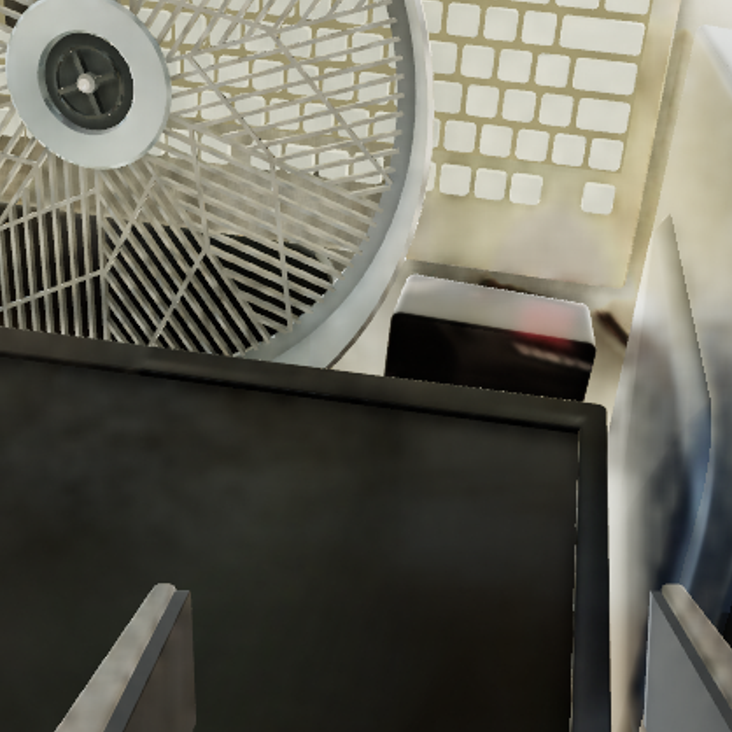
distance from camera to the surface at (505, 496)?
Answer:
0.386 metres
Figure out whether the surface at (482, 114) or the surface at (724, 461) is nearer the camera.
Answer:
the surface at (724, 461)
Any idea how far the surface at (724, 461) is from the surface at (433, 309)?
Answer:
0.275 metres
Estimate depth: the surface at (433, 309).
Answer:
0.517 metres
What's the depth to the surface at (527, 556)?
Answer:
0.360 metres
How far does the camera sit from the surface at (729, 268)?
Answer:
0.285 metres
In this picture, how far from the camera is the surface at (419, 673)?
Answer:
0.317 metres
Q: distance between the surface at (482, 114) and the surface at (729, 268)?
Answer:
0.243 metres
